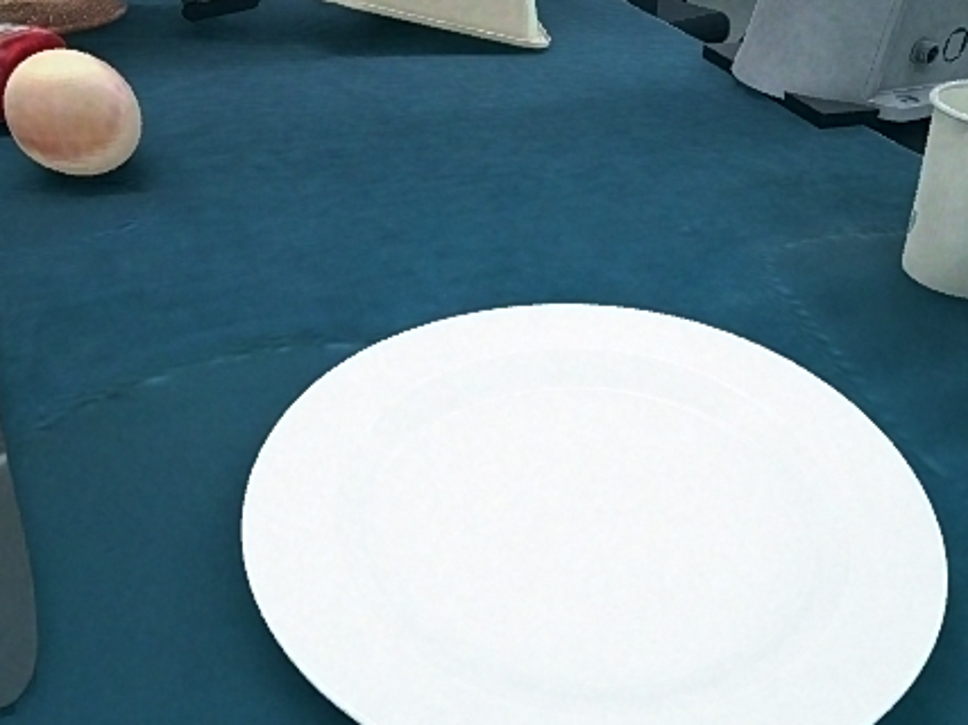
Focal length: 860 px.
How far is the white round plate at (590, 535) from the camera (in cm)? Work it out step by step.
True size ≈ 19.4 cm
Edge pixels: (245, 555), (944, 555)
Size in the image = 944 − 245 = 699 px
Distance from the camera = focal length × true size ÷ size in the image = 860 × 19.4 ÷ 699 = 23.9 cm
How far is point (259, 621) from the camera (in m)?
0.240
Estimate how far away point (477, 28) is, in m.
0.673
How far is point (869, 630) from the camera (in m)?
0.225
